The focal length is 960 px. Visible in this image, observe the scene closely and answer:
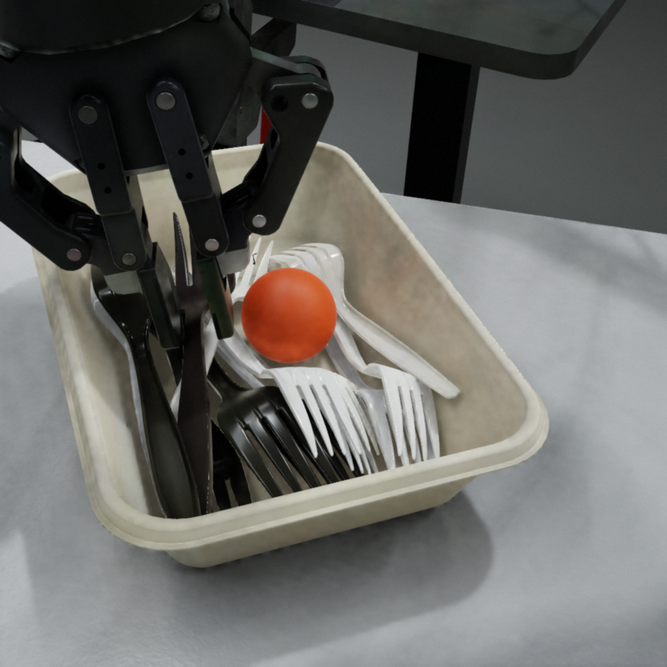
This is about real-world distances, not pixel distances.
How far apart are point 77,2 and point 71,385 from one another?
0.407ft

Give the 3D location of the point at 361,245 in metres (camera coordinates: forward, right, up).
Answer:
(0.431, 0.012, 0.039)

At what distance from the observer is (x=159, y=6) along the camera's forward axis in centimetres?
27.5

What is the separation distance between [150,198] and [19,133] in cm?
11.6

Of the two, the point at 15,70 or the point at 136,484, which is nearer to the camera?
the point at 15,70

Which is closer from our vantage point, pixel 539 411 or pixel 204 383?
pixel 539 411

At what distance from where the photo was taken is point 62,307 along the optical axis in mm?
351

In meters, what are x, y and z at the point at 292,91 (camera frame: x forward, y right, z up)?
(0.313, -0.013, 0.079)

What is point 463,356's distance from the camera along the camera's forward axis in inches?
14.18

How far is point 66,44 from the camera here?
273mm

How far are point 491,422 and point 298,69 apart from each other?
13.9 centimetres

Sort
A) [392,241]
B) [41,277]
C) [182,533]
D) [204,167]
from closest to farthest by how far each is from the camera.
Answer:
[182,533] < [204,167] < [41,277] < [392,241]

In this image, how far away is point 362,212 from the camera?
434 mm

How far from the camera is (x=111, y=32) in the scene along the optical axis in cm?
27.2

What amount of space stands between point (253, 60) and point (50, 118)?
0.225ft

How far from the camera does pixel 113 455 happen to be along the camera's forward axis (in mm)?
315

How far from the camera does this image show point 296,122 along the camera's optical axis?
31.9cm
